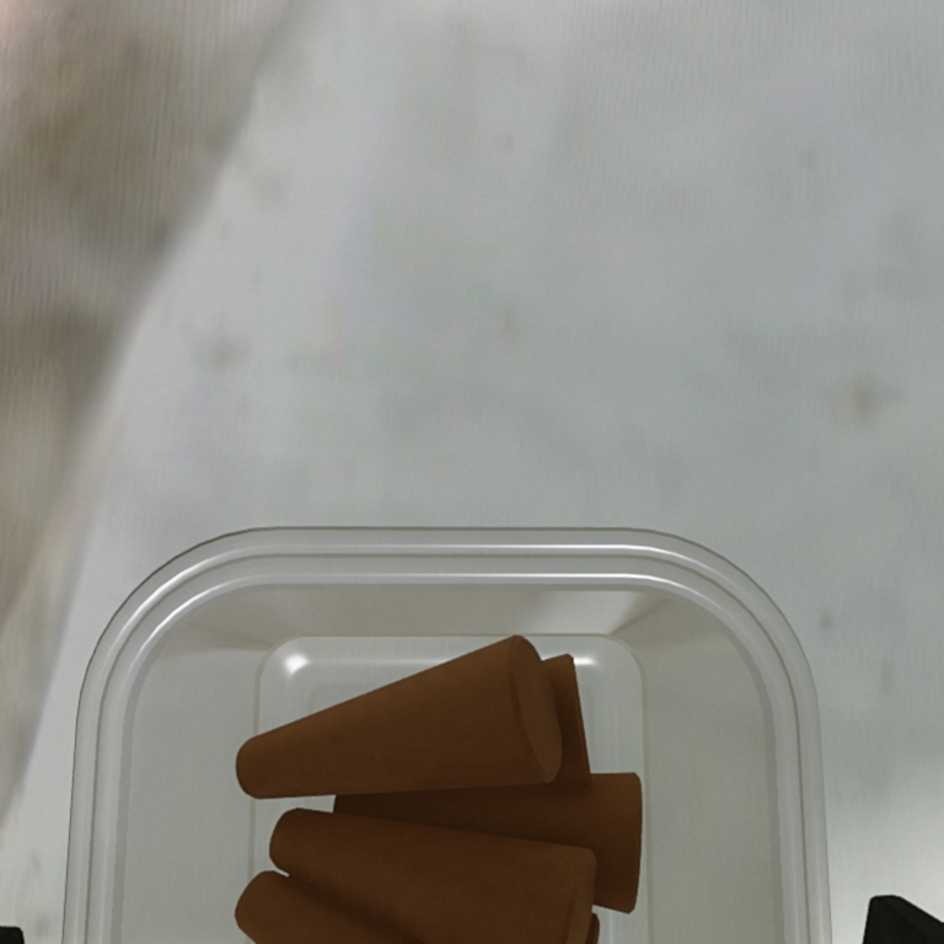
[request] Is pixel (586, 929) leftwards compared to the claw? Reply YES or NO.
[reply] NO
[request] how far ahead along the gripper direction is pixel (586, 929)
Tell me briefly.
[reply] Only counting the approach direction, pixel (586, 929) is forward of the fingertip plane by 0.5in.
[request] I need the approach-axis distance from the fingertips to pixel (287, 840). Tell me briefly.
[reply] Along the gripper's pointing direction, pixel (287, 840) lies ahead of the fingertips by 0.7in.
